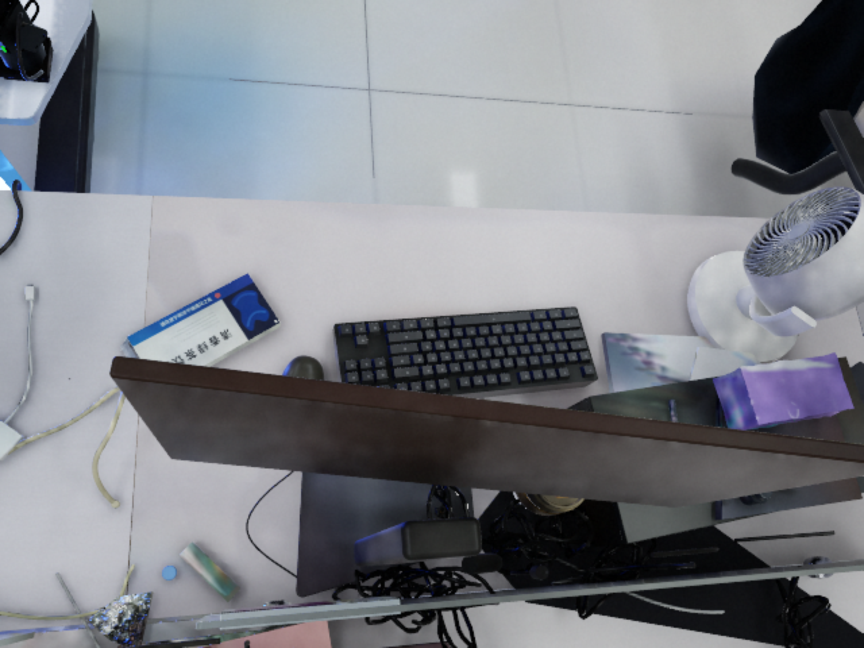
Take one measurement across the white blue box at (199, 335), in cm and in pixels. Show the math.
True span ~ 9.0 cm
Opposite edges: (184, 306), (214, 363)
Span in pixels = sqrt((214 - 184)**2 + (363 - 306)**2) = 64 px
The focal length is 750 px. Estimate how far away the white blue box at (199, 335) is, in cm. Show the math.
Distance from the camera = focal length * true span / span in pixels = 750 * 9.0 / 64 = 105.5 cm
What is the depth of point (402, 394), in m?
0.48
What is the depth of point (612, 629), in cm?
104.0
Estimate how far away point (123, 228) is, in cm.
107.3
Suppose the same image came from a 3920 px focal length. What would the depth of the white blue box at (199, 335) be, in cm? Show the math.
Distance from the camera = focal length * true span / span in pixels = 3920 * 9.0 / 64 = 551.2 cm
